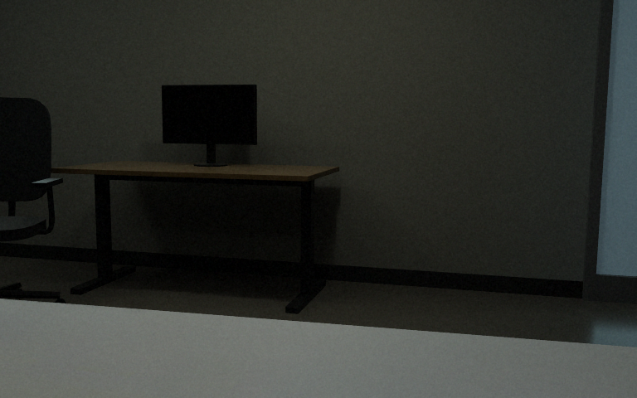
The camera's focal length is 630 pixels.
The spot at <634, 360> has a depth from the camera of 700 mm.
In this photo, of the spot at <287, 330> and the spot at <262, 387>, the more distant one is the spot at <287, 330>.
The spot at <329, 326> appears at a camera distance of 808 mm.
From the lens, the spot at <161, 334> is about 772 mm away.
The camera is separated from the spot at <50, 314> by 846 mm.
